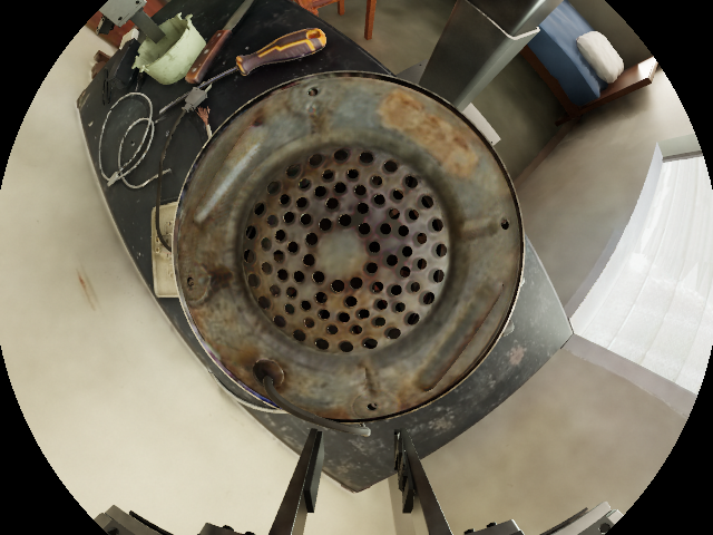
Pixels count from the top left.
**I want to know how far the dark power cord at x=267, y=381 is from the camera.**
107 millimeters

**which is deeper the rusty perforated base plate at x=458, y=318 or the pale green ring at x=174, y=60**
the pale green ring

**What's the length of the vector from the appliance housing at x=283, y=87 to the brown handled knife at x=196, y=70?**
291 millimeters

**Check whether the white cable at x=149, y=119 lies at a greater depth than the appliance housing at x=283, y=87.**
yes

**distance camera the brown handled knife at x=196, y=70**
224 millimeters

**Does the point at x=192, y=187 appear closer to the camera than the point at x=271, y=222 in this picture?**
yes

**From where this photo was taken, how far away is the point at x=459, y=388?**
284 millimeters

